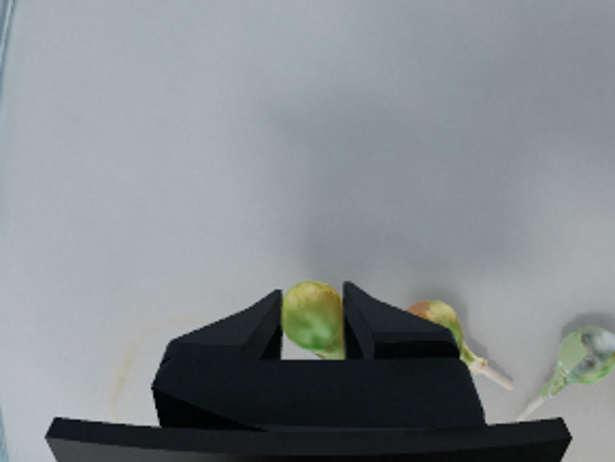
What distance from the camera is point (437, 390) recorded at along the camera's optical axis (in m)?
0.098

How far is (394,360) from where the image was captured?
10.7 cm

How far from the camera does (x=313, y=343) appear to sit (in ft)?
0.594

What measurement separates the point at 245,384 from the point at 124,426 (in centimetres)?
2.7

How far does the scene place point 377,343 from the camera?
108 millimetres

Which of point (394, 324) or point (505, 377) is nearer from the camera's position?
point (394, 324)

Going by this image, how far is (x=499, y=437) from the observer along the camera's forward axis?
0.275 feet

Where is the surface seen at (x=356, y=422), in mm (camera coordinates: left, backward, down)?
(-9, -93, 37)

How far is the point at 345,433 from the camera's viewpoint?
0.287ft

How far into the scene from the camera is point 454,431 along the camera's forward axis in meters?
0.086

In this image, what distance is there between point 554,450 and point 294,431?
51mm

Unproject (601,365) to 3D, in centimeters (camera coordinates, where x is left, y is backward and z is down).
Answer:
(-12.6, -18.7, 5.7)

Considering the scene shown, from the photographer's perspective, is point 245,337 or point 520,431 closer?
point 520,431

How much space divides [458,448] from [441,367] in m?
0.024

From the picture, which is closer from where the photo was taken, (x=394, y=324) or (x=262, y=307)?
(x=394, y=324)

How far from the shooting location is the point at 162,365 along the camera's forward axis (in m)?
0.108

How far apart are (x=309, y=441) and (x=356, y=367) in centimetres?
2.4

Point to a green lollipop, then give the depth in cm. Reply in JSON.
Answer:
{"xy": [313, 333], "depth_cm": 17.8}
